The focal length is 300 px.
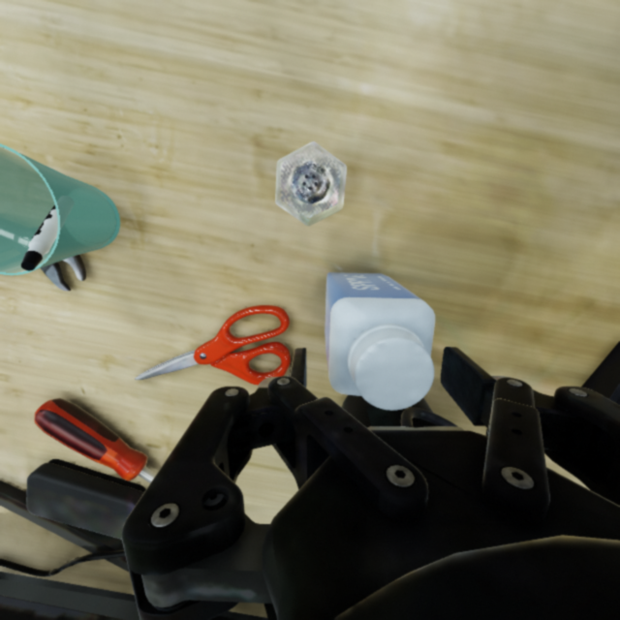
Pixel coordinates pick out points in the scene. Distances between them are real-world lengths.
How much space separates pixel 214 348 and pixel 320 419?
217mm

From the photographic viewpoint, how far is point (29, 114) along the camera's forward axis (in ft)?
0.799

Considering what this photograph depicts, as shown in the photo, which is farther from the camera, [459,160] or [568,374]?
[568,374]

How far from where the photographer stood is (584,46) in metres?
0.222

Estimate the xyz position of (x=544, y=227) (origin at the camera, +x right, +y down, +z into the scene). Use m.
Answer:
(0.200, -0.071, 0.254)

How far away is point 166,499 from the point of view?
6.5cm

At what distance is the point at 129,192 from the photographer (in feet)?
0.841

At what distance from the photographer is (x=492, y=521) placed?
2.44 inches

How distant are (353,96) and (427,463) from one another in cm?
26.0

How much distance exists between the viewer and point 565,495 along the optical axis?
6.8 centimetres

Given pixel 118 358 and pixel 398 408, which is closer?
pixel 398 408

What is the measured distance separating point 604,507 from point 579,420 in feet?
0.149

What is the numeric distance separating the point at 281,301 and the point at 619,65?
0.318 meters

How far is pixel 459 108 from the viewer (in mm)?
234

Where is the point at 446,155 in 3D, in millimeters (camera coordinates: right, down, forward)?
(111, -126, 243)

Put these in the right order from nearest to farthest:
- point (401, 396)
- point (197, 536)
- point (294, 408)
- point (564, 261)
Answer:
1. point (197, 536)
2. point (294, 408)
3. point (401, 396)
4. point (564, 261)

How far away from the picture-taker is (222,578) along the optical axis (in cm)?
6.0

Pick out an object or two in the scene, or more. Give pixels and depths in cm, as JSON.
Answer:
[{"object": "scissors", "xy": [226, 360], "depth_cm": 28.3}, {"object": "black whiteboard eraser", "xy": [79, 507], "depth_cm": 31.2}, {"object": "red handled screwdriver", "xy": [130, 465], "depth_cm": 29.8}, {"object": "pliers", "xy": [52, 270], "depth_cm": 26.3}]
